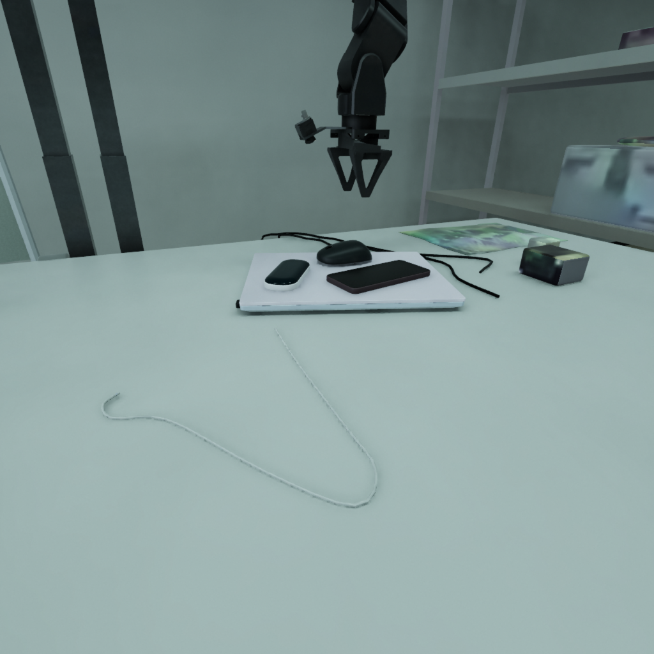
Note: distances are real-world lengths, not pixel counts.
Operator: How distant is point [163, 55] from point [30, 580]?
Robot: 215.4 cm
Operator: Please report the distance between the lens and the small black remote at pixel [296, 273].
Robot: 59.0 cm
Operator: I'm wondering how far point [260, 352] is from point [303, 234].
Robot: 54.8 cm
Operator: depth from camera for the dark rectangular box at pixel [571, 268]
Robot: 64.9 cm
Operator: How far is the black phone at pixel [360, 276] away from point [173, 264]?
Robot: 36.5 cm
Operator: Ranking the black computer mouse at pixel [342, 250] and point [260, 352] by distance from the camera, which comes out farther?
Robot: the black computer mouse at pixel [342, 250]
Operator: Distance from camera: which is greater, point [163, 55] or the black phone at pixel [360, 276]?
Robot: point [163, 55]
